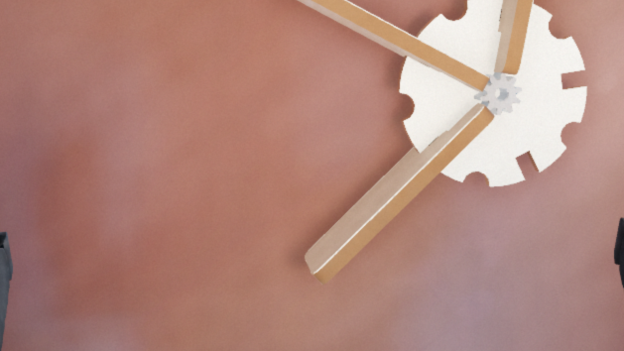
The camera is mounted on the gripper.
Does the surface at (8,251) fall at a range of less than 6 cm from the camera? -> no
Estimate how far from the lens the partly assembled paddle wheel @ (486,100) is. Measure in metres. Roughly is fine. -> roughly 0.16 m
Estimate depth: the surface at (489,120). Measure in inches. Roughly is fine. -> roughly 6 in
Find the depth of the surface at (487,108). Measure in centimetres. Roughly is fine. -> roughly 16 cm
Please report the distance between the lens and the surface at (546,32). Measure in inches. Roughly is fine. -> roughly 7 in
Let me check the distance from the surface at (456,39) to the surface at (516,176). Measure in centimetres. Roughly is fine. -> roughly 2 cm
